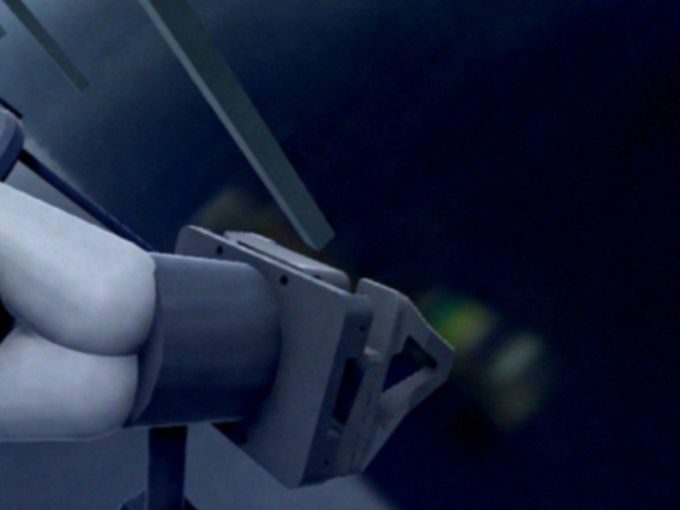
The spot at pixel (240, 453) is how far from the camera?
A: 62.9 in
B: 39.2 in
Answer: B
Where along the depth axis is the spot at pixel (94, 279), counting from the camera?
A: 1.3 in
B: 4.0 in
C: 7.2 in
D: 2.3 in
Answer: C
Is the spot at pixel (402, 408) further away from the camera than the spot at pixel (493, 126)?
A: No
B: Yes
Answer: A
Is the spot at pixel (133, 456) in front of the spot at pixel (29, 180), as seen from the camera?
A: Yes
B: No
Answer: A
